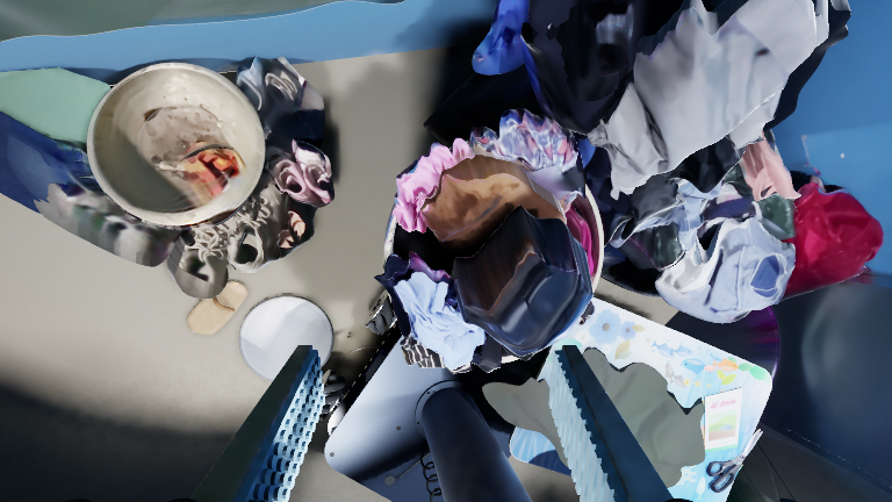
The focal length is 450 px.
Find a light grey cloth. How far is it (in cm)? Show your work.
Pixel: (670, 116)
Edge pixels: (659, 30), (737, 125)
Size in pixels = √((737 − 659)² + (125 − 30)²) = 123 px
Real size ≈ 19.4 cm
Depth = focal length × real size ÷ size in pixels = 450 × 19.4 ÷ 123 = 71.0 cm
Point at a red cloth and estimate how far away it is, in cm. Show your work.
Pixel: (835, 245)
Edge pixels: (814, 290), (842, 187)
Size in pixels = √((842 − 814)² + (290 − 187)²) = 107 px
Real size ≈ 30.9 cm
Depth = focal length × real size ÷ size in pixels = 450 × 30.9 ÷ 107 = 130.0 cm
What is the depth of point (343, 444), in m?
1.214
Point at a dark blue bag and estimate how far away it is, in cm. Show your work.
Pixel: (531, 265)
Edge pixels: (457, 304), (587, 261)
Size in pixels = √((587 − 457)² + (304 − 261)²) = 137 px
Real size ≈ 24.1 cm
Depth = focal length × real size ÷ size in pixels = 450 × 24.1 ÷ 137 = 79.2 cm
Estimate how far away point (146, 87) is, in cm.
115.4
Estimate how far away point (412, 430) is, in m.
1.247
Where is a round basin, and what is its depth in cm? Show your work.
Pixel: (126, 162)
Edge pixels: (175, 61), (175, 229)
Size in pixels = 229 − 61 = 168 px
Real size ≈ 42.2 cm
Depth = focal length × real size ÷ size in pixels = 450 × 42.2 ÷ 168 = 113.0 cm
